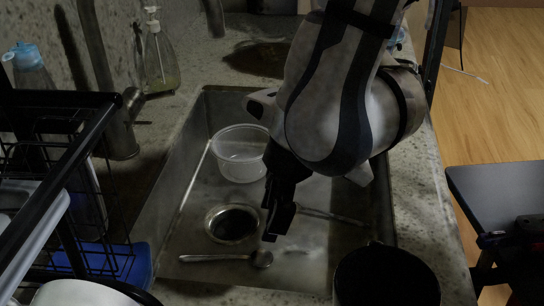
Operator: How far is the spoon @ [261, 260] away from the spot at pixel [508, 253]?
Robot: 38.6 centimeters.
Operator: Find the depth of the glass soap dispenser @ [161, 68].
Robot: 95.0 centimeters.
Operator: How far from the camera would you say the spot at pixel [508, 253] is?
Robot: 63.5 centimeters.
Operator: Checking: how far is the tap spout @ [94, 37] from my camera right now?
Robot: 68.7 centimeters.
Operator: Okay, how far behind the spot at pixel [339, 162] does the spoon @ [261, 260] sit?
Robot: 36.8 centimeters.
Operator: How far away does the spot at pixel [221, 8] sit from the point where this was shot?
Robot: 63.9 centimeters.
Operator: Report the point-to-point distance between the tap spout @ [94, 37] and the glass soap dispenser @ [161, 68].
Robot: 26.6 centimeters.
